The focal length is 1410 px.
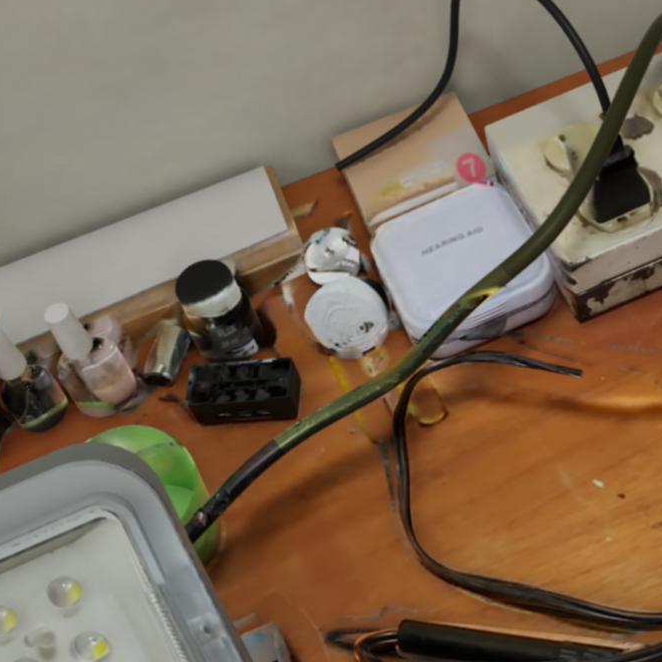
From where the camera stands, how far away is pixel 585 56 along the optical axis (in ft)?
1.833

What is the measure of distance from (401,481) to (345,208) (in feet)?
0.557

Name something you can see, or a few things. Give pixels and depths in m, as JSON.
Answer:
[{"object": "white rectangular block", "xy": [112, 258], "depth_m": 0.696}, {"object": "dark container", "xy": [215, 336], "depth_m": 0.643}]

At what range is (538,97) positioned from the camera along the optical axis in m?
0.721

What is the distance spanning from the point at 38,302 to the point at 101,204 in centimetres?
5.8

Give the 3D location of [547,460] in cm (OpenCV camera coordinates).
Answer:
(9.2, 5.5, 59.3)

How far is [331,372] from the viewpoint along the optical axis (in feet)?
2.125

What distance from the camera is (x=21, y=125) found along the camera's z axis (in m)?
0.654

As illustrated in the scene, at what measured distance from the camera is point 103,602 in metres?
0.416

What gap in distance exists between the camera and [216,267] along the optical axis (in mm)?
639

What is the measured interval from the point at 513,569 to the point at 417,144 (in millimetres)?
229

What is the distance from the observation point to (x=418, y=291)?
2.048 feet

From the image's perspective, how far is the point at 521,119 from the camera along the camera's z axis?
0.658 m

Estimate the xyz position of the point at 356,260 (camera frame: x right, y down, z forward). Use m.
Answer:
(0.012, -0.033, 0.665)
